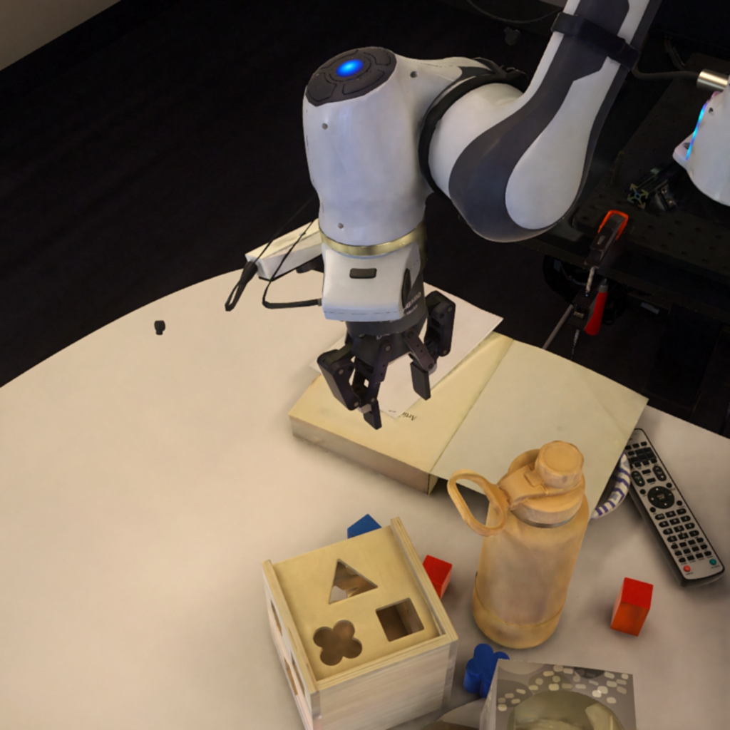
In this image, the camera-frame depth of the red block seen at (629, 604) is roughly 1006 mm.
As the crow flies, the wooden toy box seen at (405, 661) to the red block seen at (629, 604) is 259 mm.
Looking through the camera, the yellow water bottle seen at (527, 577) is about 933 mm away.
